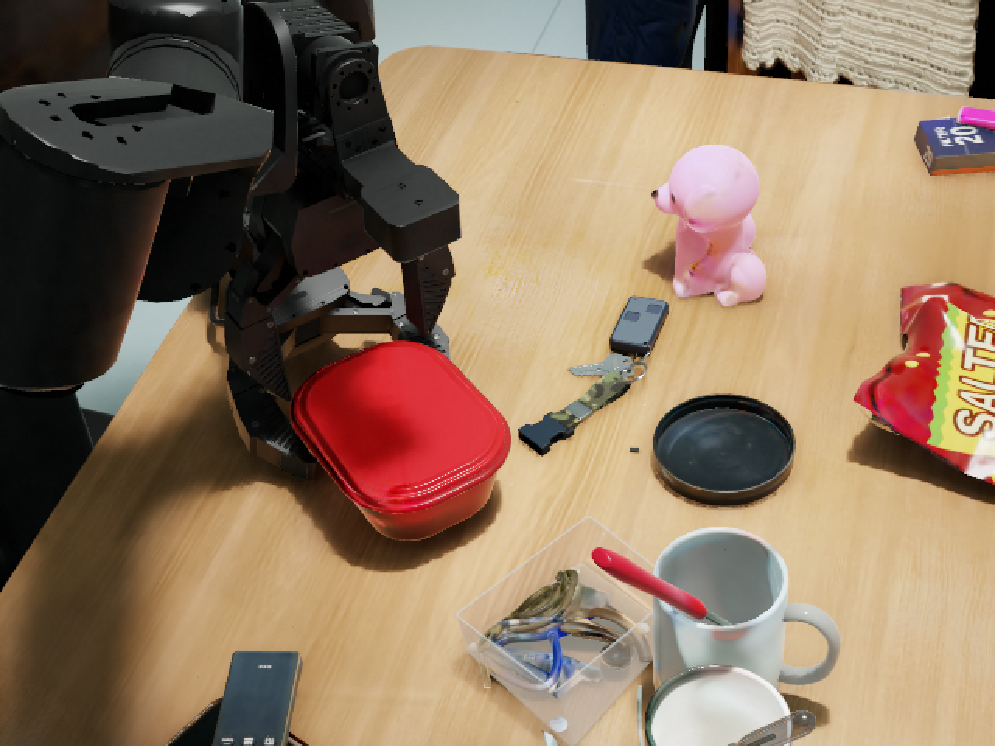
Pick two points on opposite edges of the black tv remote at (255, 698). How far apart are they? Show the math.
Physical size ≈ 4.5 cm
Opposite edges: (223, 692), (293, 706)
Apparent size = √((293 - 223)² + (706 - 692)²) = 71 px
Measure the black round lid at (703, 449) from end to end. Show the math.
Physical size ≈ 10.1 cm
Opposite edges: (652, 449), (795, 449)
Apparent size = 795 - 652 = 143 px
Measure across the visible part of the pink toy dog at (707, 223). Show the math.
Physical size ≈ 12.0 cm
Opposite edges: (701, 146), (713, 295)
Apparent size = √((713 - 701)² + (295 - 146)²) = 149 px
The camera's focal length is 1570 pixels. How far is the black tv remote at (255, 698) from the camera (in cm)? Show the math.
Distance from the camera = focal length × physical size / apparent size = 1570 × 4.5 / 71 = 99.5 cm
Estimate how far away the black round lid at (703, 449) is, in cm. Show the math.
Distance from the camera = focal length × physical size / apparent size = 1570 × 10.1 / 143 = 110.9 cm
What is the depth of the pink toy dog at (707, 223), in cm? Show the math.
Distance from the camera = focal length × physical size / apparent size = 1570 × 12.0 / 149 = 126.4 cm
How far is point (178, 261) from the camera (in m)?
0.77
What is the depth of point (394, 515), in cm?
102.7
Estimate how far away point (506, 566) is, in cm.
104.5
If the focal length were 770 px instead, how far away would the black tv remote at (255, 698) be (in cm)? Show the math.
Distance from the camera = focal length × physical size / apparent size = 770 × 4.5 / 71 = 48.8 cm
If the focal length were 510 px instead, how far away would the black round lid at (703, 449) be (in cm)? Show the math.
Distance from the camera = focal length × physical size / apparent size = 510 × 10.1 / 143 = 36.0 cm
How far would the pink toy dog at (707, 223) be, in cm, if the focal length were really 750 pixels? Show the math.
Distance from the camera = focal length × physical size / apparent size = 750 × 12.0 / 149 = 60.4 cm
